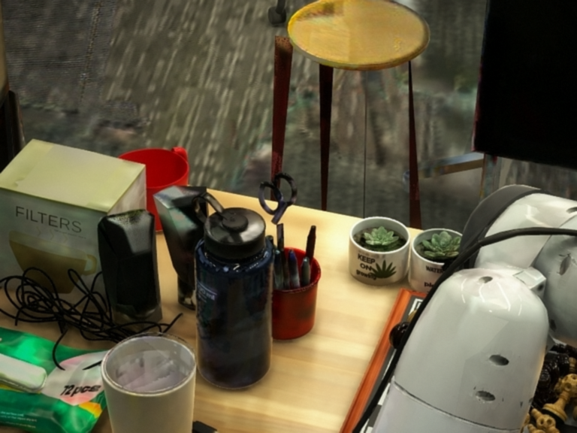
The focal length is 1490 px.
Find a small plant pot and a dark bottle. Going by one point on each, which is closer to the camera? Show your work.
Small plant pot: pixel (383, 247), depth ≈ 192.9 cm
Dark bottle: pixel (231, 306), depth ≈ 168.9 cm
Compare the depths: 168.9 < 192.9
Closer to the camera: dark bottle
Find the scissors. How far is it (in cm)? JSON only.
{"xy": [279, 212], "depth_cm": 184.8}
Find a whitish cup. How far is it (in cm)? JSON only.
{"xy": [144, 370], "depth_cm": 167.0}
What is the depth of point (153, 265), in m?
1.766
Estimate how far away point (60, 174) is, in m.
1.848
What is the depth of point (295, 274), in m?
1.775
